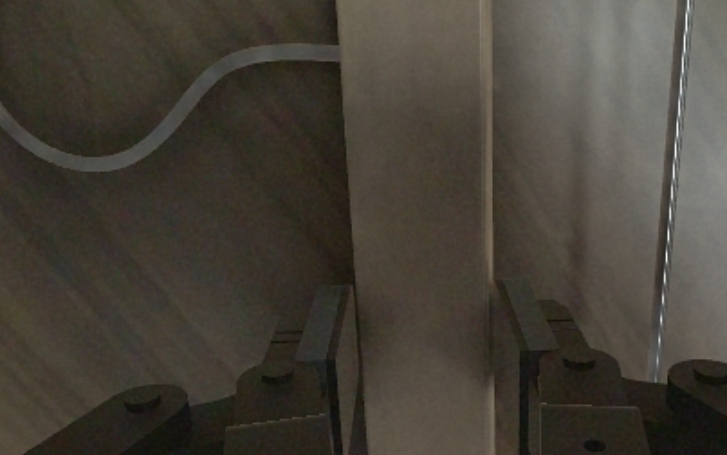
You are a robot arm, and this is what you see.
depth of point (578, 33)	15.5 centimetres
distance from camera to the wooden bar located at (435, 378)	15.0 centimetres
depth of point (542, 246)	16.7 centimetres
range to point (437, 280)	14.3 centimetres
